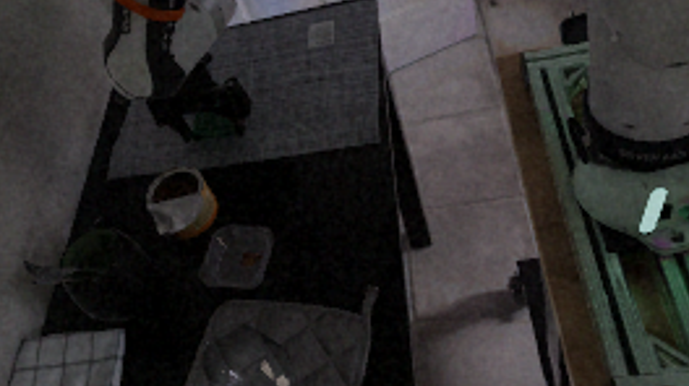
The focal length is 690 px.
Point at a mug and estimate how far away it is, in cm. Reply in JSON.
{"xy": [100, 243], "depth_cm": 91.9}
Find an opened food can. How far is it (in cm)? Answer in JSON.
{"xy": [199, 212], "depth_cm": 92.1}
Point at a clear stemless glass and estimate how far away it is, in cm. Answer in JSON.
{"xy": [238, 371], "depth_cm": 77.9}
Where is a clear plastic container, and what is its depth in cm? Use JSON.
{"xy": [233, 275], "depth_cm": 90.3}
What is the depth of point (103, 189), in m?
1.094
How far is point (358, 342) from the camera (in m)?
0.780
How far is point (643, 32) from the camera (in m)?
0.483
